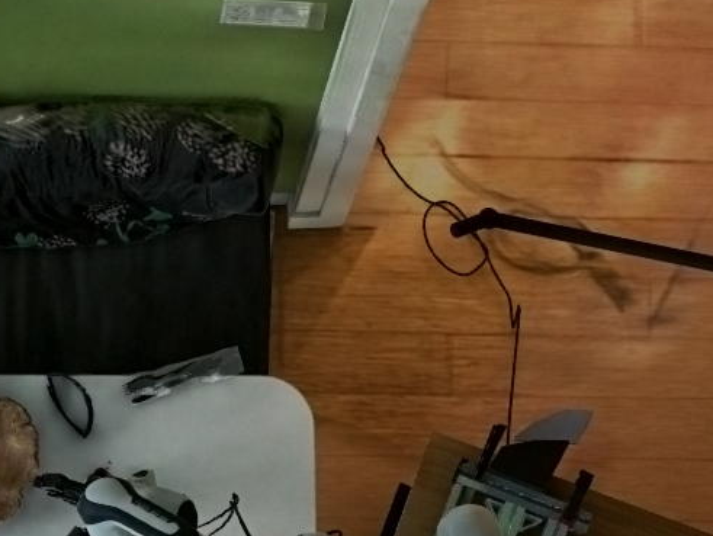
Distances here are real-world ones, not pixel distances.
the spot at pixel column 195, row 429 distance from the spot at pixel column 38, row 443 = 29cm.
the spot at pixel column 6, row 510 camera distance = 447cm.
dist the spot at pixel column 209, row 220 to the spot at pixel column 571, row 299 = 98cm.
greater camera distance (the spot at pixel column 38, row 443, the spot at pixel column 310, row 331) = The spot at pixel column 310, row 331.
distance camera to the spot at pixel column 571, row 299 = 548cm.
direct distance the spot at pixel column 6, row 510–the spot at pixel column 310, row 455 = 57cm.
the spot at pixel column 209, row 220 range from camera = 489cm.
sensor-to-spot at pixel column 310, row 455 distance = 461cm.
